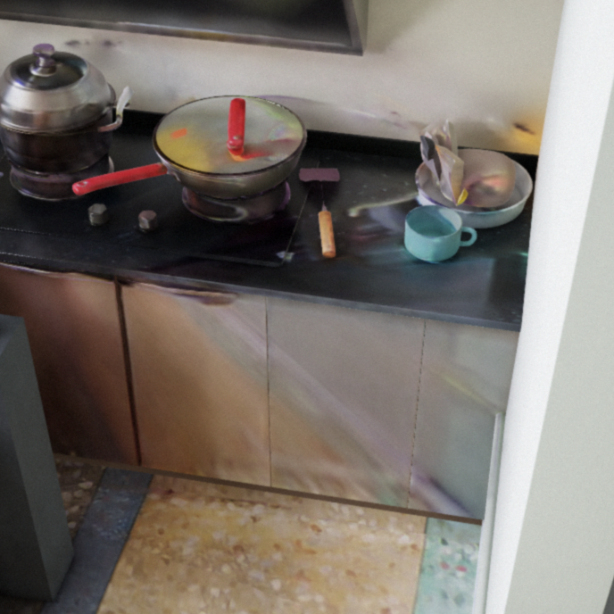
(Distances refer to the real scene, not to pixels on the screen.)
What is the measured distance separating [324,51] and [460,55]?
29.5 cm

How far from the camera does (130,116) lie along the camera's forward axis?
2.734 m

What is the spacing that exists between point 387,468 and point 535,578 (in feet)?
3.897

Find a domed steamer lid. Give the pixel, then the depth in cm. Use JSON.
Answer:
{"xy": [33, 91], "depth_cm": 236.2}

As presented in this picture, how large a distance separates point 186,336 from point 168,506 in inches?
22.84

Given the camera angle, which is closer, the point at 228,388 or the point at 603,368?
the point at 603,368

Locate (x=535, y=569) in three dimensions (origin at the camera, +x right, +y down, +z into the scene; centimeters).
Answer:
(28.0, 32.2, 136.6)

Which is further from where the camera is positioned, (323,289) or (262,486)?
(262,486)

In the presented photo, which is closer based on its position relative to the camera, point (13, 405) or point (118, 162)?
point (13, 405)

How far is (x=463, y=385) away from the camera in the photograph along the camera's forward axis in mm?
2351

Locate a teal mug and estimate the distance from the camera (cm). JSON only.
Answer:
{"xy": [431, 234], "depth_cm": 241.3}

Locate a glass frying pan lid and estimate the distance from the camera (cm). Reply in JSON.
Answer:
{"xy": [178, 137], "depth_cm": 237.4}

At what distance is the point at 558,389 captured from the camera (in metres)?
1.176

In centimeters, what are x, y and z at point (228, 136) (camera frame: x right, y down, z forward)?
(-15.7, -34.1, 228.3)

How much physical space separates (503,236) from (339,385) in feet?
1.559

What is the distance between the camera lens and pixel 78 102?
2.383 metres

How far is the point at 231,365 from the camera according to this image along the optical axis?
245.2 centimetres

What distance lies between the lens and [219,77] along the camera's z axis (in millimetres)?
2626

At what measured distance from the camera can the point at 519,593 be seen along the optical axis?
4.594ft

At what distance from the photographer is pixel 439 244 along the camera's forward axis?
2307 mm
